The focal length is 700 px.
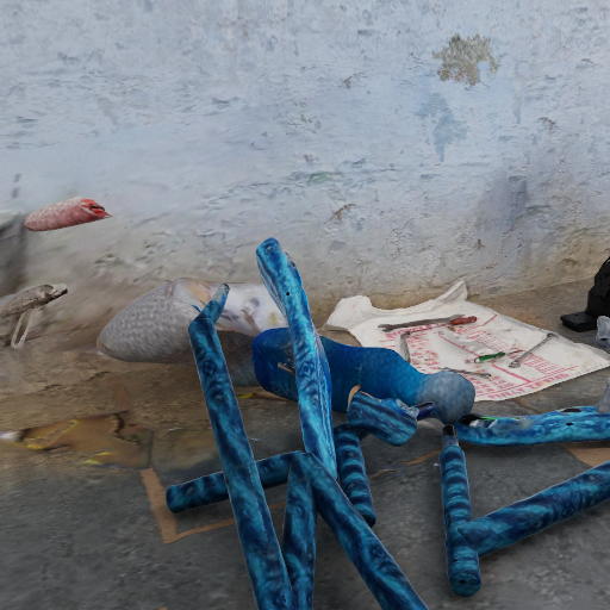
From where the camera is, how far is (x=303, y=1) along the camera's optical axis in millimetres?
1623

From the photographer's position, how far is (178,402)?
154.7 centimetres

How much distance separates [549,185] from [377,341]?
2.478ft

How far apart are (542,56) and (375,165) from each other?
0.59 metres

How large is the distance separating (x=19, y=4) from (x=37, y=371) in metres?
0.79

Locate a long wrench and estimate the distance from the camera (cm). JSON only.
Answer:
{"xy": [409, 324], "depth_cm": 188.5}

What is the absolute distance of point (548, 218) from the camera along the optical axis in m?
2.11

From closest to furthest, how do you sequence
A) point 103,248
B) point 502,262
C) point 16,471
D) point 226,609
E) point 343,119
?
point 226,609 → point 16,471 → point 103,248 → point 343,119 → point 502,262

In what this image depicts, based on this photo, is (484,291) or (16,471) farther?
(484,291)

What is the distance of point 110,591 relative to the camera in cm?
99.5

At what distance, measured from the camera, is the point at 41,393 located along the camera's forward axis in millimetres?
1604

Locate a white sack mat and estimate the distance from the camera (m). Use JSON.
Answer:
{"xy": [487, 329], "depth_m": 1.857}

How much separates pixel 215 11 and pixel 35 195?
570mm

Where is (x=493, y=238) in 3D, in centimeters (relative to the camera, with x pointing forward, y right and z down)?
(204.1, 55.4, -19.4)

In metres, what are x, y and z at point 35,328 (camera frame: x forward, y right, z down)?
(1.574, -0.611, 0.053)

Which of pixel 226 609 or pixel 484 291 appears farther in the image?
pixel 484 291

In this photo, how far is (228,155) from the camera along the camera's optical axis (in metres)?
1.64

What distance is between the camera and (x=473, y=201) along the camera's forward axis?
6.472 feet

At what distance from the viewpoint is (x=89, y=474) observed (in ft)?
4.25
